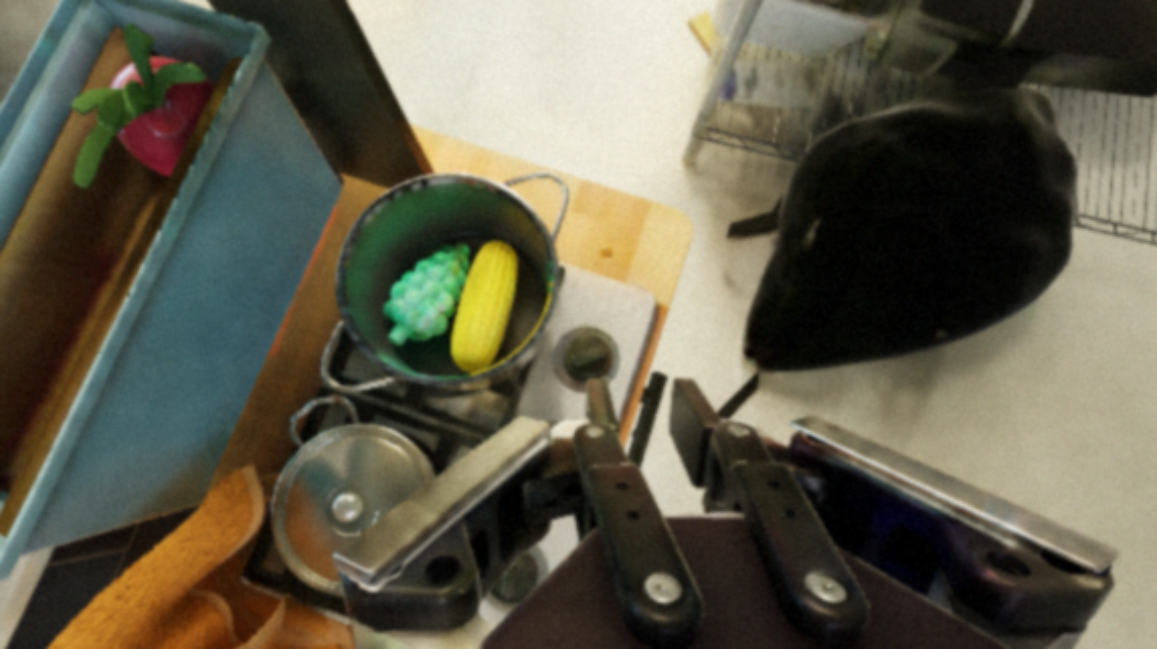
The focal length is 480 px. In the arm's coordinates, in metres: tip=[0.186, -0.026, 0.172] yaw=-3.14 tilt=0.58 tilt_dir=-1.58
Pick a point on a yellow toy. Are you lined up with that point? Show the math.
Yellow toy: pixel (476, 326)
Spot straight below the gripper: (596, 430)
Gap right in the image ≈ -0.080 m
Gap up in the image ≈ 0.062 m
Image right, in the arm's axes = (cos(yaw), sin(yaw)) = (cos(-3.14), sin(-3.14)) = (-1.000, -0.002)
Image up, in the arm's axes = (-sin(yaw), cos(yaw)) = (0.002, -1.000)
Move = gap right × image right + gap up × image up = -0.080 × (-1.000, -0.002) + 0.062 × (0.002, -1.000) = (0.080, -0.062) m
Goal = tip + move = (0.186, -0.026) + (0.080, -0.062) = (0.266, -0.088) m
Distance to move = √(0.080² + (-0.062)²) = 0.101 m
Lined up (within 0.02 m)? 0.101 ≥ 0.02, so no
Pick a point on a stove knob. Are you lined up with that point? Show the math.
Stove knob: pixel (595, 362)
Spot straight below the gripper: (596, 430)
Gap right in the image ≈ -0.001 m
Gap up in the image ≈ 0.047 m
Image right, in the arm's axes = (cos(yaw), sin(yaw)) = (cos(-3.14), sin(-3.14)) = (-1.000, -0.002)
Image up, in the arm's axes = (-sin(yaw), cos(yaw)) = (0.002, -1.000)
Move = gap right × image right + gap up × image up = -0.001 × (-1.000, -0.002) + 0.047 × (0.002, -1.000) = (0.001, -0.047) m
Goal = tip + move = (0.186, -0.026) + (0.001, -0.047) = (0.187, -0.073) m
Distance to move = √(0.001² + (-0.047)²) = 0.047 m
Lined up (within 0.02 m)? 0.047 ≥ 0.02, so no
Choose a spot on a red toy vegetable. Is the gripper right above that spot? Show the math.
Red toy vegetable: pixel (168, 100)
Spot straight below the gripper: (596, 430)
Gap right in the image ≈ -0.209 m
Gap up in the image ≈ 0.143 m
Image right, in the arm's axes = (cos(yaw), sin(yaw)) = (cos(-3.14), sin(-3.14)) = (-1.000, -0.002)
Image up, in the arm's axes = (-sin(yaw), cos(yaw)) = (0.002, -1.000)
Move = gap right × image right + gap up × image up = -0.209 × (-1.000, -0.002) + 0.143 × (0.002, -1.000) = (0.209, -0.143) m
Goal = tip + move = (0.186, -0.026) + (0.209, -0.143) = (0.395, -0.169) m
Distance to move = √(0.209² + (-0.143)²) = 0.253 m
Lined up (within 0.02 m)? 0.253 ≥ 0.02, so no
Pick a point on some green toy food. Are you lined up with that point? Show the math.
Green toy food: pixel (423, 316)
Spot straight below the gripper: (596, 430)
Gap right in the image ≈ -0.113 m
Gap up in the image ≈ 0.068 m
Image right, in the arm's axes = (cos(yaw), sin(yaw)) = (cos(-3.14), sin(-3.14)) = (-1.000, -0.002)
Image up, in the arm's axes = (-sin(yaw), cos(yaw)) = (0.002, -1.000)
Move = gap right × image right + gap up × image up = -0.113 × (-1.000, -0.002) + 0.068 × (0.002, -1.000) = (0.113, -0.068) m
Goal = tip + move = (0.186, -0.026) + (0.113, -0.068) = (0.299, -0.094) m
Distance to move = √(0.113² + (-0.068)²) = 0.132 m
Lined up (within 0.02 m)? 0.132 ≥ 0.02, so no
